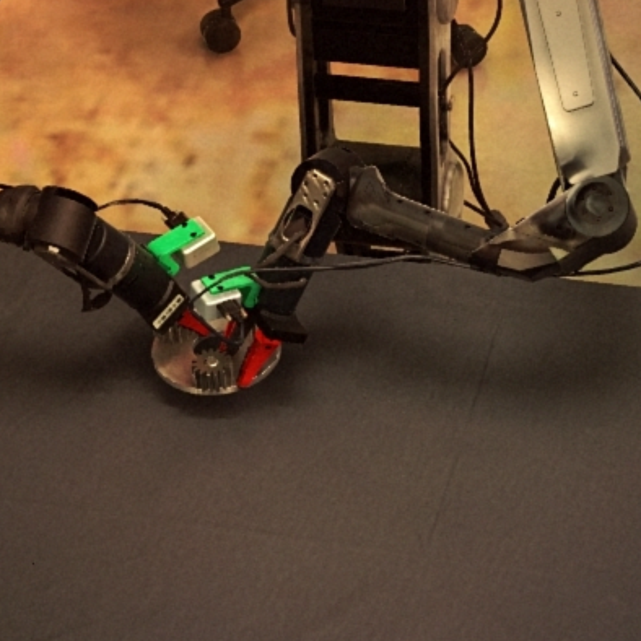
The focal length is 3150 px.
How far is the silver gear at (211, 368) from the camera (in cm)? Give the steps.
Actual size ≈ 4.4 cm
Edge pixels: (209, 349), (215, 390)
Size in the image = √((215 − 209)² + (390 − 349)²) = 41 px
Depth = focal length × actual size ÷ size in the image = 3150 × 4.4 ÷ 41 = 338.0 cm
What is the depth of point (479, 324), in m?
3.392
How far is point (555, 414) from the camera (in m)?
3.276
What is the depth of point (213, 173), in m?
5.083
